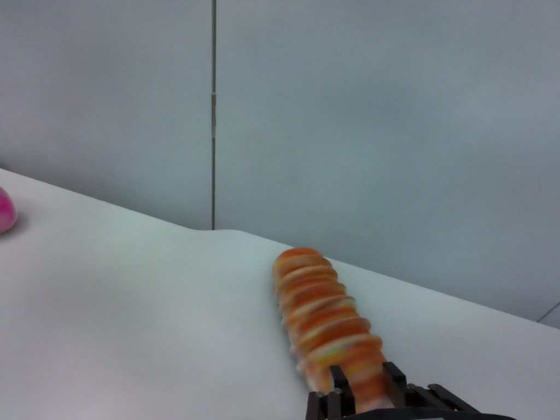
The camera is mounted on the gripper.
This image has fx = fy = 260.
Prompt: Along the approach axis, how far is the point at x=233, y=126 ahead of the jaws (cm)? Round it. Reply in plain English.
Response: Looks like 8cm.

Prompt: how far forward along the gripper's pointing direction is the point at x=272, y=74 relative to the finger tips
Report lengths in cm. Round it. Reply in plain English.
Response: Estimated 4cm.

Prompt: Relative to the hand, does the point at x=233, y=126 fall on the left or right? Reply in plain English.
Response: Left.

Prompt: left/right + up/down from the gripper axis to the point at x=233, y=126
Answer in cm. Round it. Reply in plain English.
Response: The in-plane displacement from the gripper axis to the point at x=233, y=126 amounts to 10cm left and 20cm up.

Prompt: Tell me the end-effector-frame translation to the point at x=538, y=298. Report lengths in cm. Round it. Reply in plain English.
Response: 22cm right, 3cm up and 10cm forward to get there.

